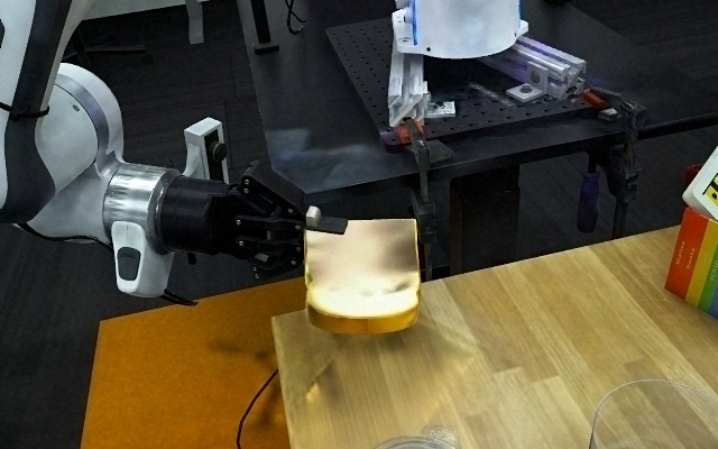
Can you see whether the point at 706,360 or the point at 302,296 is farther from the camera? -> point at 302,296
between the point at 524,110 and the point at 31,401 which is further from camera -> point at 31,401
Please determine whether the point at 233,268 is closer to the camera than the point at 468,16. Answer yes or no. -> no
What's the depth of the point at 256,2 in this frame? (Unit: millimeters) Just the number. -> 1062
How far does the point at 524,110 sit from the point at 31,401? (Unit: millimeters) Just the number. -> 1326
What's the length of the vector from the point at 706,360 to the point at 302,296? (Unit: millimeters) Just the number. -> 1248
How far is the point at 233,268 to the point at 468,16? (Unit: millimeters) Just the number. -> 1205
